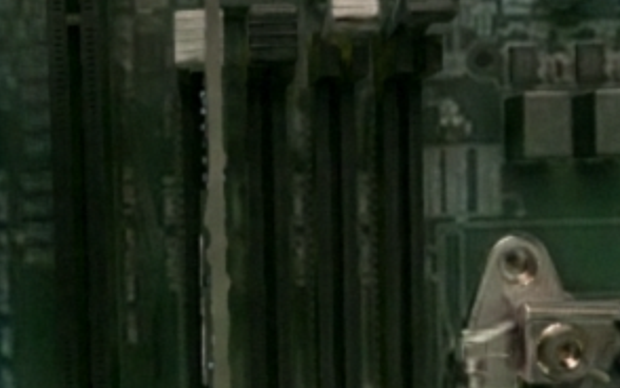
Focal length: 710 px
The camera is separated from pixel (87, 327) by 0.106m.
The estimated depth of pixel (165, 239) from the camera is 0.110m.
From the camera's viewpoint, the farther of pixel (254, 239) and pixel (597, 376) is pixel (254, 239).
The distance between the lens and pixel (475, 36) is 0.118m.
